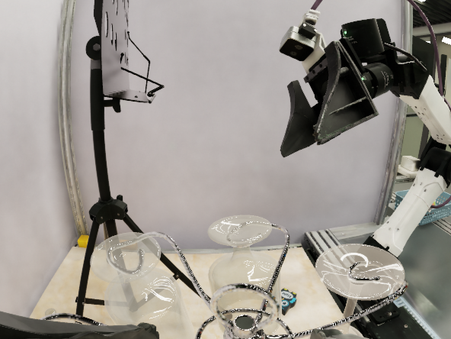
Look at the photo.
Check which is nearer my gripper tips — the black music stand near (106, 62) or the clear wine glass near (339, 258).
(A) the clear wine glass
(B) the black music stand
(A)
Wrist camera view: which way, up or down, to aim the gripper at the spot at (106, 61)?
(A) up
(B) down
(A)
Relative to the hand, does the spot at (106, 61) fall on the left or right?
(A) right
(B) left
(B)
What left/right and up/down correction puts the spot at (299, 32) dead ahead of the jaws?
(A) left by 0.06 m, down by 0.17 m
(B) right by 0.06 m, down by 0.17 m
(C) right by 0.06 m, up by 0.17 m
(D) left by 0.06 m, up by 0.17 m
(C)
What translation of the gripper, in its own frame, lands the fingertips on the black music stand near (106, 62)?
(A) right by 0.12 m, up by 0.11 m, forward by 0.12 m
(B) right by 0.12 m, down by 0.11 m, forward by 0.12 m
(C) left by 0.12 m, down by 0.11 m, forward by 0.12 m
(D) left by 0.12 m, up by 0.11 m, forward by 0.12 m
(D)
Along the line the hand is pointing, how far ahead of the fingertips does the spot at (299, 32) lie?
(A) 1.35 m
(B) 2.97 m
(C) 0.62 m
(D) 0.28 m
(D)
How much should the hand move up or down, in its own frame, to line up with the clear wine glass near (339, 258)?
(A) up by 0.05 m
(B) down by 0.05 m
(B)
